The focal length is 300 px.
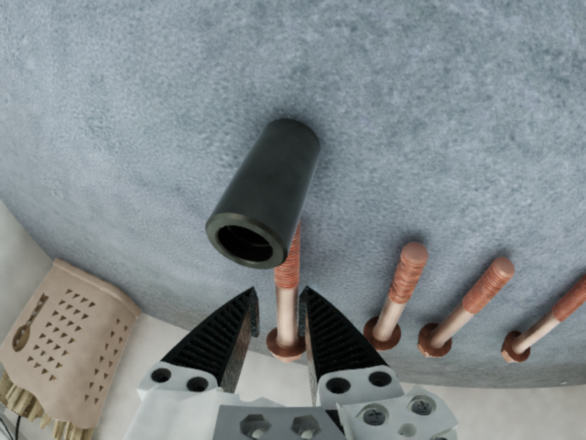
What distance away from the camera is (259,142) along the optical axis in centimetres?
6.9

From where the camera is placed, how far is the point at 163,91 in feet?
0.255

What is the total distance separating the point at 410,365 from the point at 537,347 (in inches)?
4.01

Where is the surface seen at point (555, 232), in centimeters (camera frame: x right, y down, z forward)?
(9.2, 0.4, 7.5)

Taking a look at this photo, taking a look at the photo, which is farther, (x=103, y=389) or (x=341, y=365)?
(x=103, y=389)

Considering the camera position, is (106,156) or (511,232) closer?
(511,232)

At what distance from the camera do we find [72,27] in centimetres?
6.3

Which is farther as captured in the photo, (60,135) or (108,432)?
(108,432)

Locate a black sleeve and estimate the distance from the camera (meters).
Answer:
(262, 210), 0.054 meters

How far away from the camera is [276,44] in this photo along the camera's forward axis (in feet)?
0.200

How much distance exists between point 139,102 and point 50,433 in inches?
14.82

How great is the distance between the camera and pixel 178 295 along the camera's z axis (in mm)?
209

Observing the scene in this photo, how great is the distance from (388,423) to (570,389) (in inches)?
15.91

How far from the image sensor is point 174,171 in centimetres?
10.4

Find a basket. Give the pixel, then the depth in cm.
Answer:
(100, 321), 22.7 cm

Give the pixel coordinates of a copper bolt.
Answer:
[500, 273]

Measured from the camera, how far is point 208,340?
0.286ft

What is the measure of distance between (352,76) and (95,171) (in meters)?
0.122

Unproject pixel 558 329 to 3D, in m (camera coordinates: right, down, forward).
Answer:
(0.162, 0.067, 0.119)

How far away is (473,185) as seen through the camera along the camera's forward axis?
0.074m
